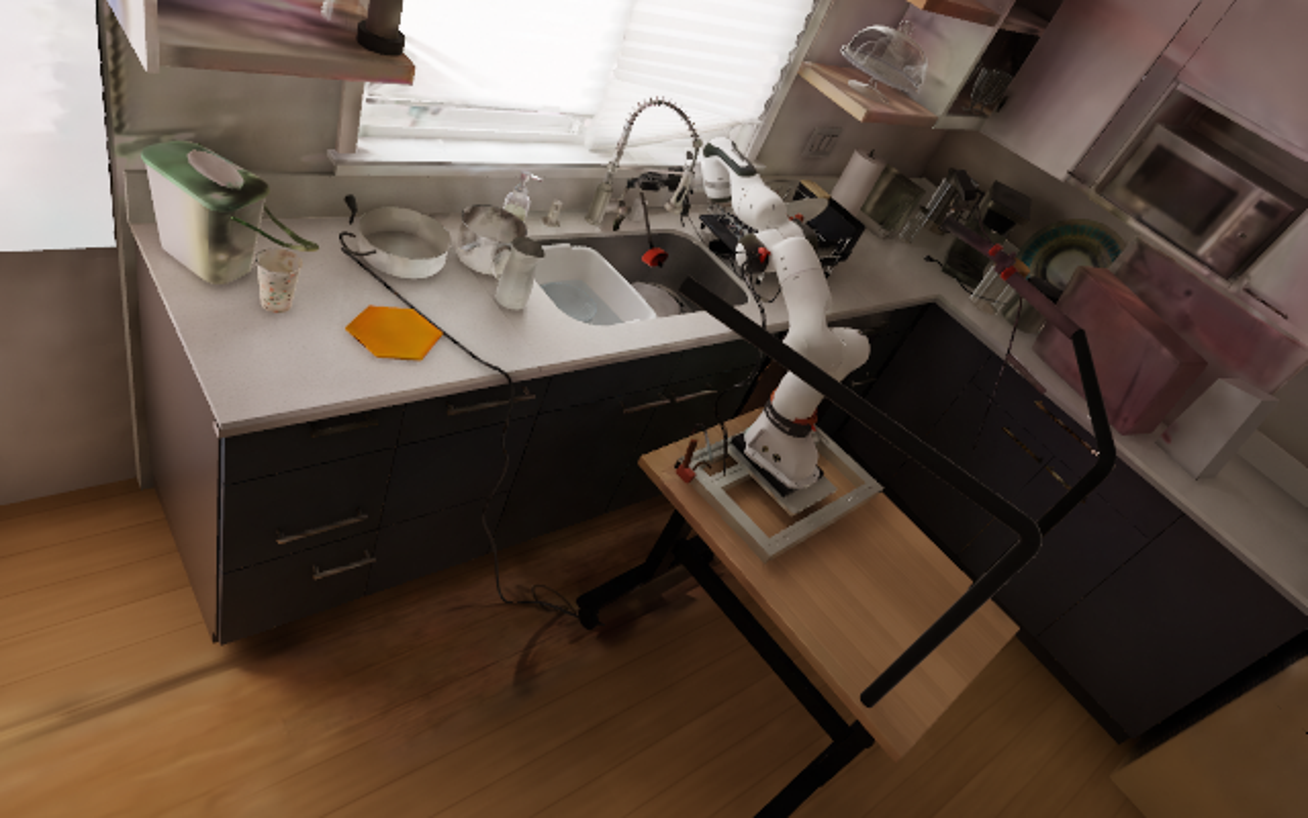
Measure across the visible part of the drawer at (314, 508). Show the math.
Physical size: about 35.8 cm
Edges: (221, 527), (385, 494)
Size in pixels = sqrt((385 - 221)^2 + (527 - 494)^2) = 167 px
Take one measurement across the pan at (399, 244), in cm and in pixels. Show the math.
Physical size: about 21.7 cm
Edges: (358, 227), (445, 256)
Size in pixels = sqrt((445 - 358)^2 + (256 - 227)^2) = 92 px
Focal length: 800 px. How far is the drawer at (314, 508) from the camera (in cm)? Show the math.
Distance from the camera = focal length * physical size / size in pixels = 800 * 35.8 / 167 = 171.5 cm
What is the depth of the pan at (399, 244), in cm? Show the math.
Distance from the camera = focal length * physical size / size in pixels = 800 * 21.7 / 92 = 188.7 cm
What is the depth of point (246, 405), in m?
1.492
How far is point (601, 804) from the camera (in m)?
2.111
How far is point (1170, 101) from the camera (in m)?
2.656
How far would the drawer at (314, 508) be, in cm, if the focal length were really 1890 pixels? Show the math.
Distance from the camera = focal length * physical size / size in pixels = 1890 * 35.8 / 167 = 405.2 cm
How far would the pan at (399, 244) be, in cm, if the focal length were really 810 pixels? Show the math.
Distance from the camera = focal length * physical size / size in pixels = 810 * 21.7 / 92 = 191.1 cm
